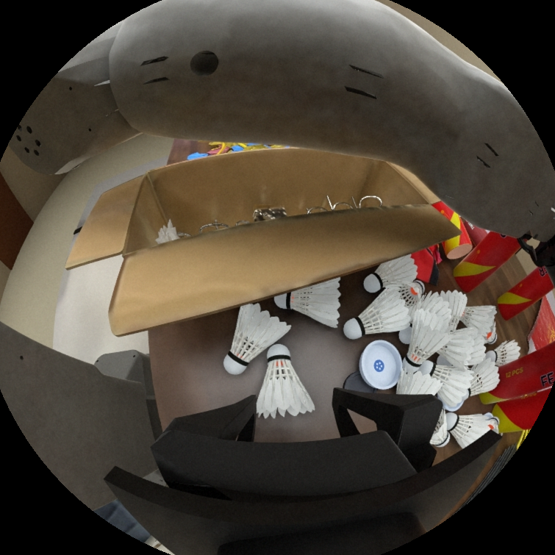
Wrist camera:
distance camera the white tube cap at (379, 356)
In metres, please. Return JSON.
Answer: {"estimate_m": 0.213}
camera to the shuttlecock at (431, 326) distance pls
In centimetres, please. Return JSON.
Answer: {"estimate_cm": 19.6}
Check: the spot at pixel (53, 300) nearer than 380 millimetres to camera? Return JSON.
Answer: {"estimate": false}
